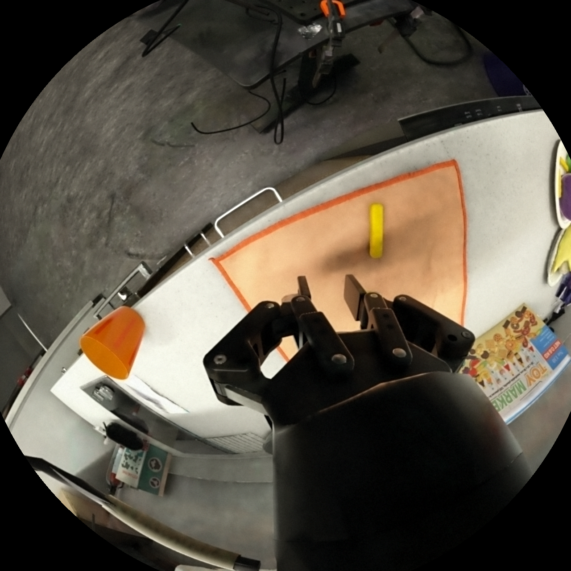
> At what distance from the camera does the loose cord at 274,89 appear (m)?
It's about 0.226 m away.
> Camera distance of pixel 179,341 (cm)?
27.0 cm from the camera.
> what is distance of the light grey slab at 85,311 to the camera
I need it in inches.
It's 42.2 in away.
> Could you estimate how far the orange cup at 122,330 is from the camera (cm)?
20.1 cm from the camera.
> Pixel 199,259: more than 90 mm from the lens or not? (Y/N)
Y
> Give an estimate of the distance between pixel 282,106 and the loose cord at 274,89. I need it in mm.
Roughly 666 mm.
